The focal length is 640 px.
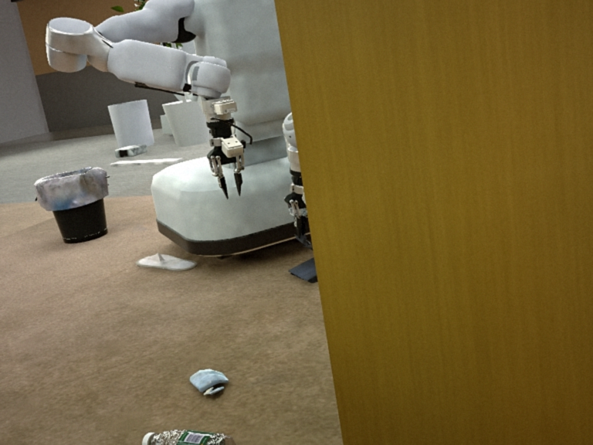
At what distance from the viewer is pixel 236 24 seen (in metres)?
1.75

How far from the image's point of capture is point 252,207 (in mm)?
1875

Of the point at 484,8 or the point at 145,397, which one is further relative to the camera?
the point at 145,397

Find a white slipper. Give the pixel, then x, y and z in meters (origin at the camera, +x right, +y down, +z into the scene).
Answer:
(169, 263), at (-0.413, 0.132, 2.081)

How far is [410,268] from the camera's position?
0.74m

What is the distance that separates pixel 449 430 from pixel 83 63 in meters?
1.23

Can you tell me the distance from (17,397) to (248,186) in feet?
2.74

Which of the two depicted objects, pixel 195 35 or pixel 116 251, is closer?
pixel 195 35

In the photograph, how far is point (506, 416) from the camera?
74.3 centimetres

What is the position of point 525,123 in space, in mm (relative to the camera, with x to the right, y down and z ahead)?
(228, -98, 639)

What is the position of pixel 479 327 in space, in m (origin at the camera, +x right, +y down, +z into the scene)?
(0.207, 0.119, 0.725)

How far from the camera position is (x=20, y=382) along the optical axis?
141.1 centimetres

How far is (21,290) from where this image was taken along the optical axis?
6.810ft

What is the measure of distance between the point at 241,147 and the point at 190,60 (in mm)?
243

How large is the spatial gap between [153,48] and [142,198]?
1880 millimetres

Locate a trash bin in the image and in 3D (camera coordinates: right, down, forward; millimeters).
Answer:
(79,205), at (-853, -65, 2515)

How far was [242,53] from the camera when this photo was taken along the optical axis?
177.7cm

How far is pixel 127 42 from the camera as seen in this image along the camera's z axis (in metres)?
1.52

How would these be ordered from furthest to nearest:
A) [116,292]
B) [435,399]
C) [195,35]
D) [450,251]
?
[116,292]
[195,35]
[435,399]
[450,251]
